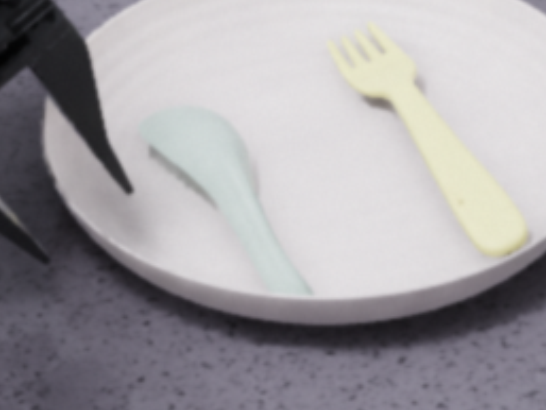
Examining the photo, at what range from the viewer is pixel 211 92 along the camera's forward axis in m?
1.669

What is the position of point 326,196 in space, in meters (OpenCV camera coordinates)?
(0.020, -0.003, 1.613)

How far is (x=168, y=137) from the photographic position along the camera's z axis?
161.6cm

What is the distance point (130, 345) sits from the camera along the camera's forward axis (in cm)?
155.1

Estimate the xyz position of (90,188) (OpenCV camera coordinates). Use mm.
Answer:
(-70, -7, 1612)

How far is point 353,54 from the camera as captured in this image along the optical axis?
1.680 meters

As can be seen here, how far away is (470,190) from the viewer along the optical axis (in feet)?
5.236

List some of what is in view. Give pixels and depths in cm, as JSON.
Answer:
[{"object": "yellow fork", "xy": [468, 196], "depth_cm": 159.4}, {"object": "pale green spoon", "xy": [230, 175], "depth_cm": 159.4}]

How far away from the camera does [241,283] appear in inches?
61.88

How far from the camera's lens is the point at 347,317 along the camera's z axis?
153.2 cm

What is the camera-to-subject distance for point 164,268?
1.534m
